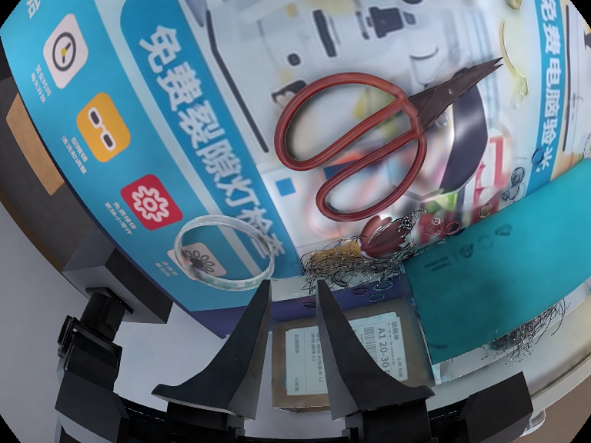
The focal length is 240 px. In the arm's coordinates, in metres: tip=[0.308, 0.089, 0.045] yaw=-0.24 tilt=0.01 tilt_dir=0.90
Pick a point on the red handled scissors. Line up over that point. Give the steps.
Red handled scissors: pixel (433, 104)
Spot straight below the gripper: (294, 212)
Gap right in the picture ≈ 0.083 m
Gap up in the picture ≈ 0.087 m
Picture right, in the arm's axes = (cos(yaw), sin(yaw)) = (cos(-0.24), sin(-0.24)) = (0.971, -0.238)
Picture up, in the arm's axes = (-sin(yaw), cos(yaw)) = (0.238, 0.971)
Move = gap right × picture right + gap up × picture up = 0.083 × (0.971, -0.238) + 0.087 × (0.238, 0.971) = (0.101, 0.065) m
New position = tip + move = (0.308, 0.089) + (0.101, 0.065) = (0.409, 0.154) m
Length of the move = √(0.101² + 0.065²) = 0.120 m
Lined up before the move (within 0.02 m)? 0.120 ≥ 0.02, so no
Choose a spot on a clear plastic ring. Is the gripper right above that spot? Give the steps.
Clear plastic ring: pixel (239, 244)
Spot straight below the gripper: (294, 212)
Gap right in the picture ≈ -0.045 m
Gap up in the picture ≈ -0.031 m
Picture right, in the arm's axes = (cos(yaw), sin(yaw)) = (cos(-0.24), sin(-0.24)) = (0.971, -0.238)
Picture up, in the arm's axes = (-sin(yaw), cos(yaw)) = (0.238, 0.971)
Move = gap right × picture right + gap up × picture up = -0.045 × (0.971, -0.238) + (-0.031) × (0.238, 0.971) = (-0.051, -0.019) m
New position = tip + move = (0.308, 0.089) + (-0.051, -0.019) = (0.257, 0.070) m
Length of the move = √((-0.051)² + (-0.019)²) = 0.054 m
Lined up (within 0.02 m)? 0.054 ≥ 0.02, so no
